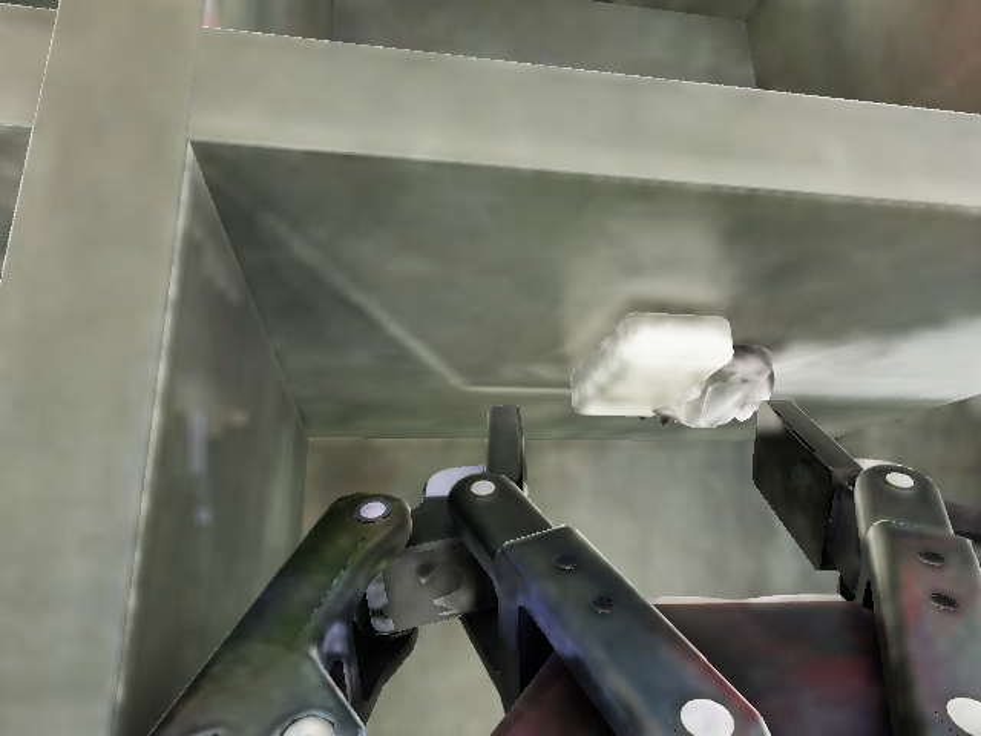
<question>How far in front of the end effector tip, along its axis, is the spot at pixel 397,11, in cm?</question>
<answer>24.0</answer>
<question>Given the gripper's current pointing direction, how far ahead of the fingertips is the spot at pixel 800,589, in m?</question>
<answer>0.094</answer>
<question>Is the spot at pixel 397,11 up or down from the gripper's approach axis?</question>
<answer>up</answer>
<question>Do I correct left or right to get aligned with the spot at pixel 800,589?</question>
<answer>right</answer>
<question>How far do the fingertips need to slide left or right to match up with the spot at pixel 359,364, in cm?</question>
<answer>7.2 left</answer>
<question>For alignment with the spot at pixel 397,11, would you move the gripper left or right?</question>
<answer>left</answer>
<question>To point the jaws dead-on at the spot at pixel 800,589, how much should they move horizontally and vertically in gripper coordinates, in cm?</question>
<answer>10.0 right; 12.1 down</answer>
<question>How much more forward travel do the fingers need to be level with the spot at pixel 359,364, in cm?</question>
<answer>2.2</answer>
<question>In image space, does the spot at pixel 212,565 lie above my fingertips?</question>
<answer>no</answer>
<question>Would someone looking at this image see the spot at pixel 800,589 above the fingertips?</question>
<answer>no</answer>
